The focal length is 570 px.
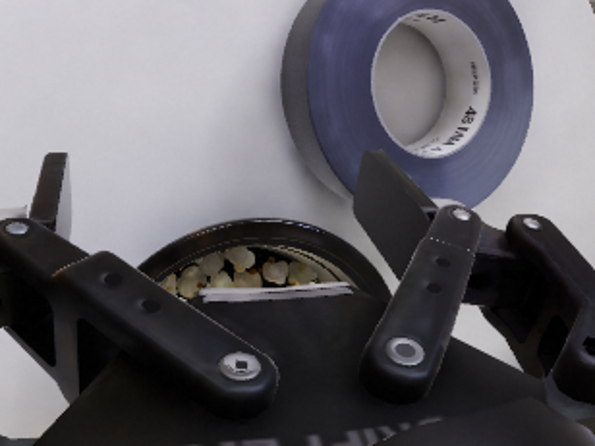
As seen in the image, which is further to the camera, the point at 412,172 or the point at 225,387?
the point at 412,172

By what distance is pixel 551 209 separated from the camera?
41.6 centimetres

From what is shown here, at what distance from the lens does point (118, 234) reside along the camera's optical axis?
31.6 centimetres

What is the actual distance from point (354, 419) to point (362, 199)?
9.9 centimetres

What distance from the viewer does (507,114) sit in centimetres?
32.8

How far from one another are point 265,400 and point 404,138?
30.3cm

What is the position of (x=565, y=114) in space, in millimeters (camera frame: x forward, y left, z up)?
(404, -209, 73)

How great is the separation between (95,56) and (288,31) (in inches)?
4.48

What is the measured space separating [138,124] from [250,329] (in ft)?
0.779

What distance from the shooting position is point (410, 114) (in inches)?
14.13

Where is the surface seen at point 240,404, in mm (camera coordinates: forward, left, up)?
(74, 7, -24)

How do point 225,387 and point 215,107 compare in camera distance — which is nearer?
point 225,387

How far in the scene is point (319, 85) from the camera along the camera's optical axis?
0.937 ft

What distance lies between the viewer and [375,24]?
0.948ft

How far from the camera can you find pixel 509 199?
1.311 feet

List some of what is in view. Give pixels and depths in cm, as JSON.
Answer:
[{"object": "blue tape roll", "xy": [501, 95], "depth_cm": 32.4}]

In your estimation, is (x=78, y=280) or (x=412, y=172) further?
(x=412, y=172)

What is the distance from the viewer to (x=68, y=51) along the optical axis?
0.284 m
